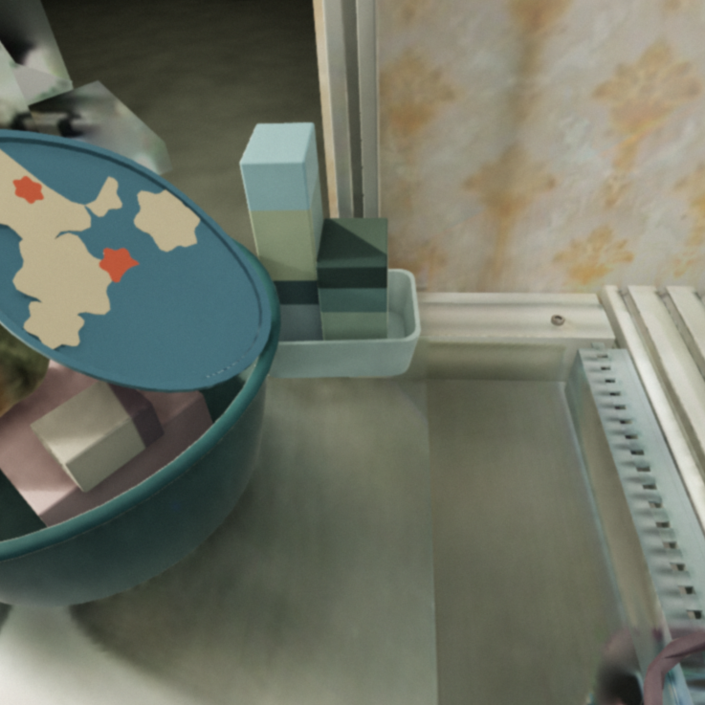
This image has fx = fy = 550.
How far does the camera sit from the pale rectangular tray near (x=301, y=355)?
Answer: 368mm
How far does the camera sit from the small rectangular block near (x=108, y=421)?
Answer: 272mm
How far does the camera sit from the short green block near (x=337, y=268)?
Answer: 328mm
